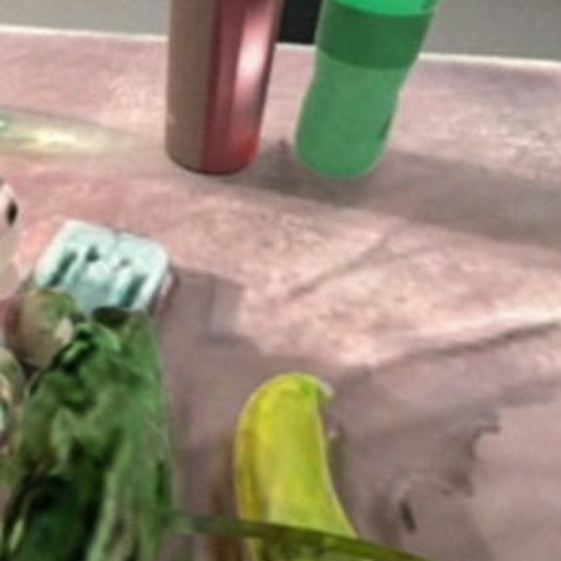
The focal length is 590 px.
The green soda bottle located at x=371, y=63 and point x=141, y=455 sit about 0.257 m from each other.
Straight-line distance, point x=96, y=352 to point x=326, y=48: 0.236 m.
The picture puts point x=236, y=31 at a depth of 0.321 m.
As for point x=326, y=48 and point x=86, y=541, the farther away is point x=326, y=48.
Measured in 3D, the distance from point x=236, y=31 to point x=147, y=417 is 0.216 m.
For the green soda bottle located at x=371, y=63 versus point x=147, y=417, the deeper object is the green soda bottle located at x=371, y=63.
